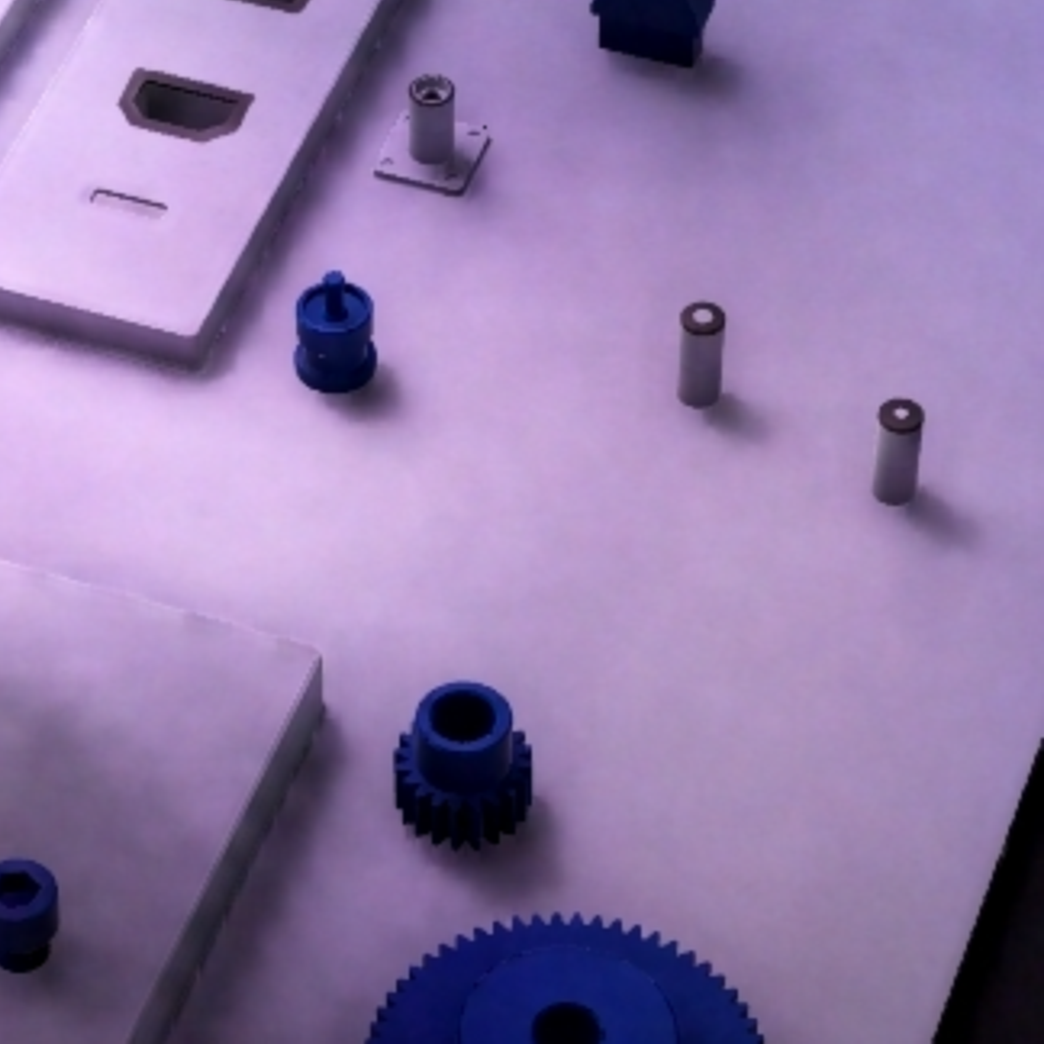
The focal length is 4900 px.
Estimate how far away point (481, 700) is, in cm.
78.5
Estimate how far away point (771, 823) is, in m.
0.790
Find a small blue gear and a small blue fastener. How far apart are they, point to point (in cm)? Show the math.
Small blue gear: at (452, 733), depth ≈ 79.3 cm
Small blue fastener: at (30, 923), depth ≈ 74.9 cm
Gap across the image ≈ 7.3 cm
Depth gap = 79.3 - 74.9 = 4.4 cm
Distance = √(gap across the image² + depth gap²) = √(7.3² + 4.4²) = 8.5 cm
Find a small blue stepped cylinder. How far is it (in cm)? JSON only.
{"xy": [339, 339], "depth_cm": 85.2}
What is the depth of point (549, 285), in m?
0.877
